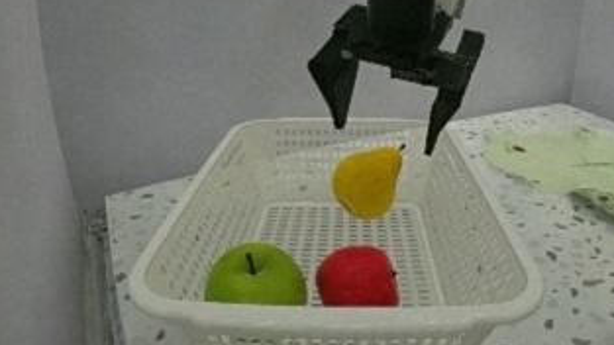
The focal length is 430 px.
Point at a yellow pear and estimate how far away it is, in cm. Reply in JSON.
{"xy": [373, 195], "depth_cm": 45.3}
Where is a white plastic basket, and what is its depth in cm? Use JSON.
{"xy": [281, 326], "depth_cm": 21.3}
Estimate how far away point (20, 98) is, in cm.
31.6
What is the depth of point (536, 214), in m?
0.529
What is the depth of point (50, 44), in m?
0.444
